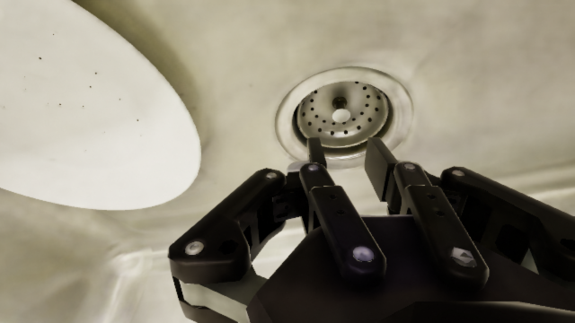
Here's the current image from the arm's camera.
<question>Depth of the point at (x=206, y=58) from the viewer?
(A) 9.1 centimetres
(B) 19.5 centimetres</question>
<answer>B</answer>
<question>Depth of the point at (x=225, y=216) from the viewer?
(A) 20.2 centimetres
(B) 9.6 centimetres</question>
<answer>B</answer>
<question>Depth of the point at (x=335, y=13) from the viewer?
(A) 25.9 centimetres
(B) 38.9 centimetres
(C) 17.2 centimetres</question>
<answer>C</answer>
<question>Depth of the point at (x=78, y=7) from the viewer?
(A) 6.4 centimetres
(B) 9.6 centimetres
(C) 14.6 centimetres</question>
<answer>C</answer>
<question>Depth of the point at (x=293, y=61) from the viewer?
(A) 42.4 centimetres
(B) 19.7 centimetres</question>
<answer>B</answer>
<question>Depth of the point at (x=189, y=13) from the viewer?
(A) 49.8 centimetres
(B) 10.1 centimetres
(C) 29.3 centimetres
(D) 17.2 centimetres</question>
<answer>D</answer>
